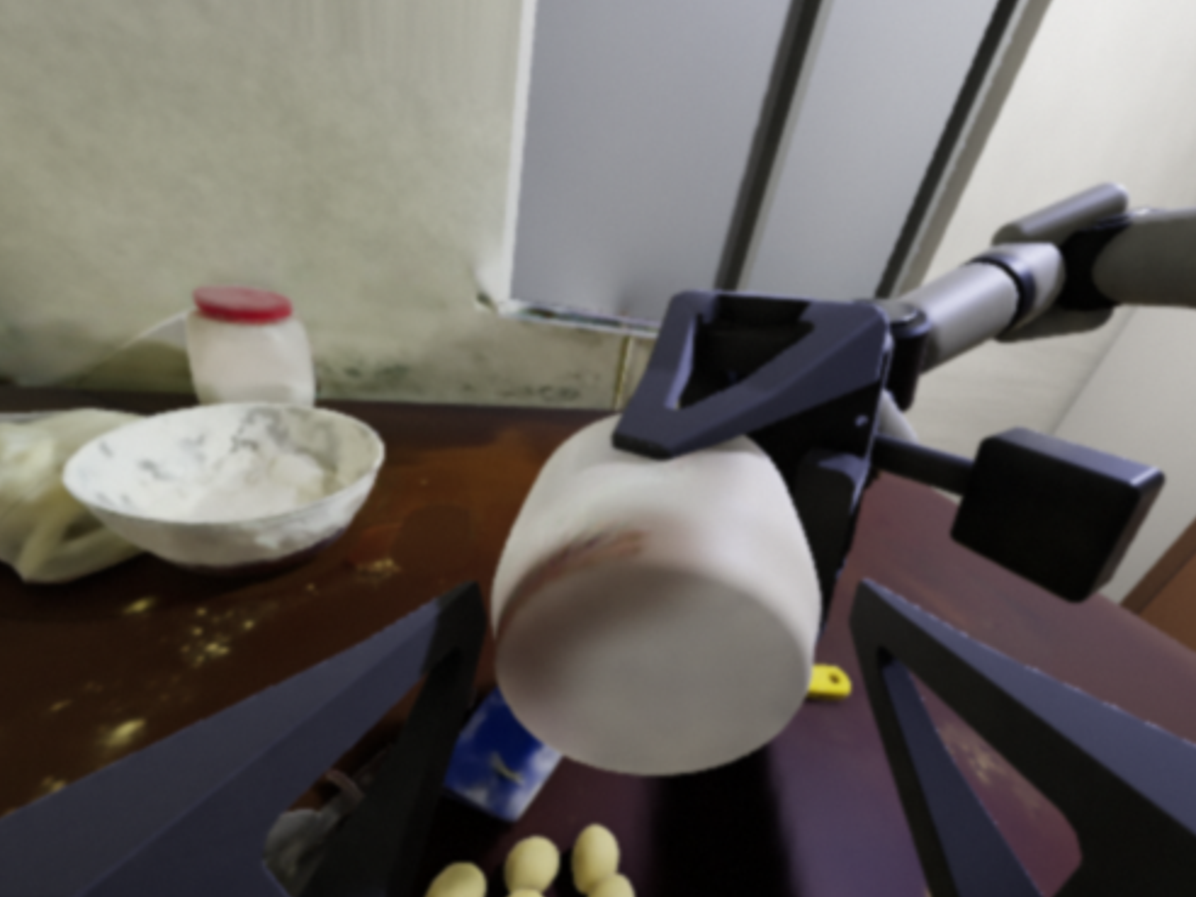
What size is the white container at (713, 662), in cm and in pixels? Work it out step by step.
Real size ≈ 6.5 cm
Opposite edges: (496, 571), (818, 628)
Size in the image = √((818 − 496)² + (628 − 571)²) = 327 px
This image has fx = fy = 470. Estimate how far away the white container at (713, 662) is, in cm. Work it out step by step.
Depth = focal length × real size / size in the image = 470 × 6.5 / 327 = 9.3 cm
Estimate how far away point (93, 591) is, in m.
0.382
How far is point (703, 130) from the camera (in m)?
0.914
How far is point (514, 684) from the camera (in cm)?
9.3
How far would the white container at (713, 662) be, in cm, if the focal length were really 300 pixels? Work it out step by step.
Depth = focal length × real size / size in the image = 300 × 6.5 / 327 = 6.0 cm
